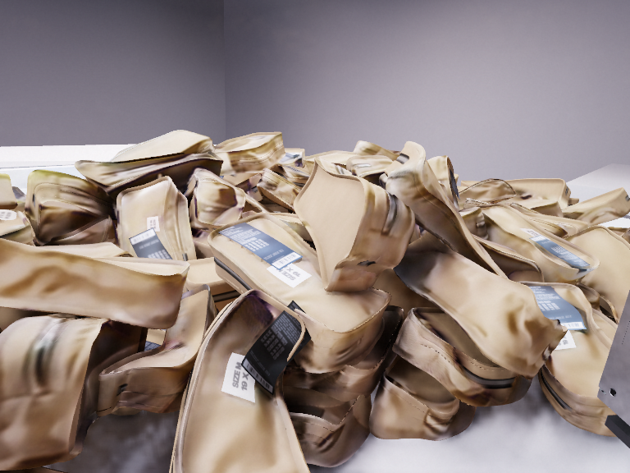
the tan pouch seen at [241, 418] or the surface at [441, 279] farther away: The surface at [441, 279]
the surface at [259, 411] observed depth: 0.295 m
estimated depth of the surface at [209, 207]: 0.585 m
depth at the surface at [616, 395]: 0.224 m
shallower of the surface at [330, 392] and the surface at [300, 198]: The surface at [330, 392]
